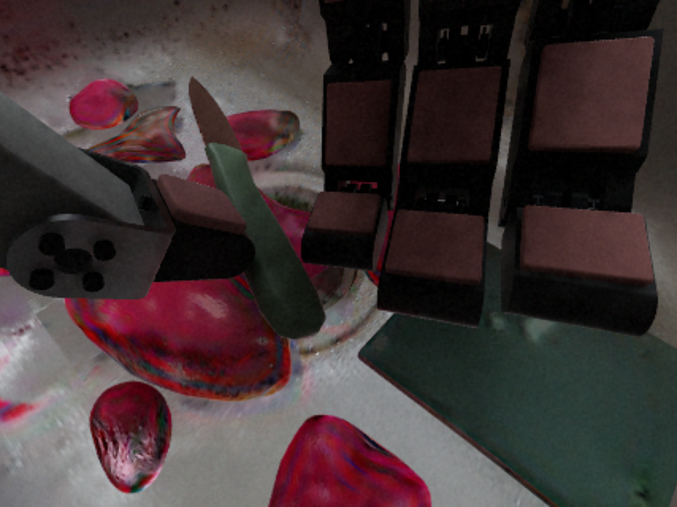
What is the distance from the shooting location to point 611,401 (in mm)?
125

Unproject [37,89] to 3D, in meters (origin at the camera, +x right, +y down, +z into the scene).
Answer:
(-0.184, -0.100, 0.188)

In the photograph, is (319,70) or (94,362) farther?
(319,70)

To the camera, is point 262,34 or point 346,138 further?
point 262,34

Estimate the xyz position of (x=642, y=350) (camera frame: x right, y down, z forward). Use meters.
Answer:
(0.117, 0.038, 0.136)

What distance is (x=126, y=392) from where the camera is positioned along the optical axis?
0.11 metres

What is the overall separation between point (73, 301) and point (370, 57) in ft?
0.49

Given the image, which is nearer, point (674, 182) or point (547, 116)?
point (547, 116)

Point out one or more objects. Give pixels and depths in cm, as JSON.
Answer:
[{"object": "green handled paring knife", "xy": [278, 273], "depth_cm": 9.7}, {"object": "dragon fruit peel", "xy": [130, 411], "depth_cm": 11.0}]

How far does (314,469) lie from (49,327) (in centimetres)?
11.8

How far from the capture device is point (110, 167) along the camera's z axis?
0.276ft

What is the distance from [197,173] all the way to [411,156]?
12.0 centimetres

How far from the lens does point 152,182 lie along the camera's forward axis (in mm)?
86

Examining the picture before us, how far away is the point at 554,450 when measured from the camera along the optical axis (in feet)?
0.38

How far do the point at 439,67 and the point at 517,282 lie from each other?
0.237 ft

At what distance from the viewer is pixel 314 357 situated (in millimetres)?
140

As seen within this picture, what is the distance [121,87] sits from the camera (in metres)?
0.20

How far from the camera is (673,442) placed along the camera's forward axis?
0.388 ft
